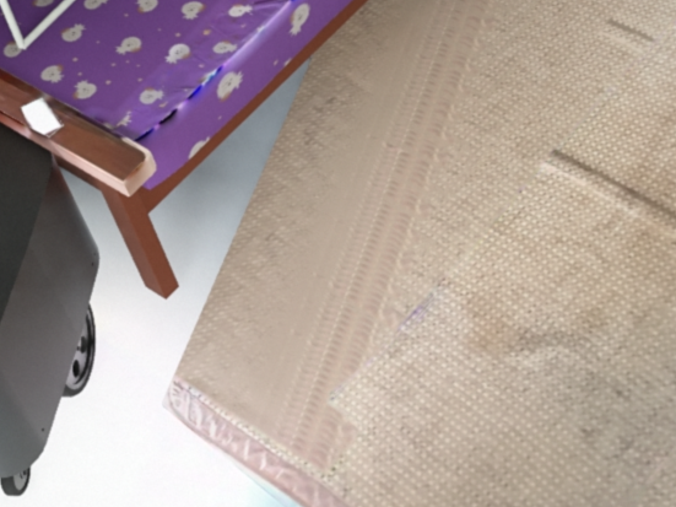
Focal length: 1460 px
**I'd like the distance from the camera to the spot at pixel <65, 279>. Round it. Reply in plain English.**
It's about 9 ft away.

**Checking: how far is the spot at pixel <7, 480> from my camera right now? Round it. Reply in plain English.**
Depth: 8 ft.

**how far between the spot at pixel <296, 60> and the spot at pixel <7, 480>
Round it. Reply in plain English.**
Roughly 3 ft.

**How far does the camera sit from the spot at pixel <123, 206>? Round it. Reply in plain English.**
Somewhere near 9 ft.

